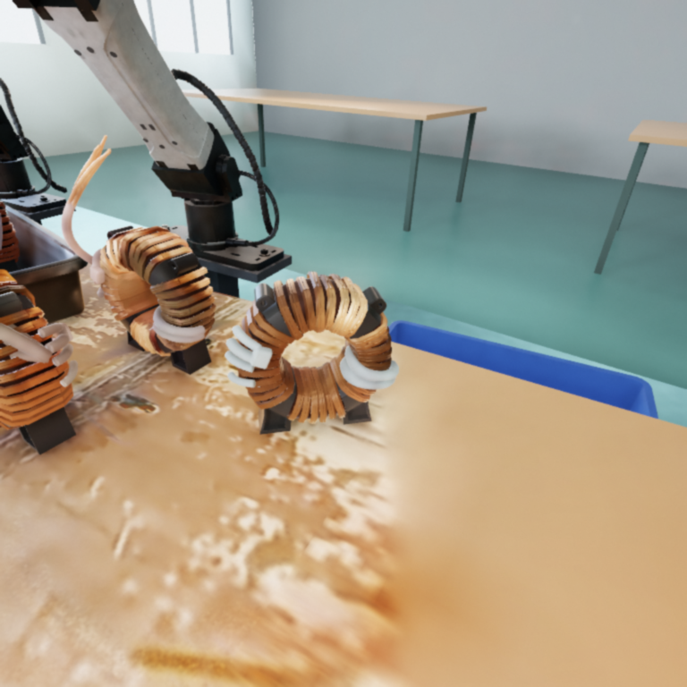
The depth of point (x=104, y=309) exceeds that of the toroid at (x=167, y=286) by 15 centimeters.
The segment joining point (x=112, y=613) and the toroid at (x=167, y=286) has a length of 22 centimeters.
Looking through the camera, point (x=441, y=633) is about 23 centimeters away.
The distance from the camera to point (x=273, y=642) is 22 centimeters.
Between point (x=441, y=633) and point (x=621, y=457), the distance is 20 centimeters.
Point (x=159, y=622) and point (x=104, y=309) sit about 37 centimeters from each other.
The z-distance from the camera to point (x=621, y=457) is 34 centimeters.
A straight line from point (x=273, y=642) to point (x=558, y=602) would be 15 centimeters long.
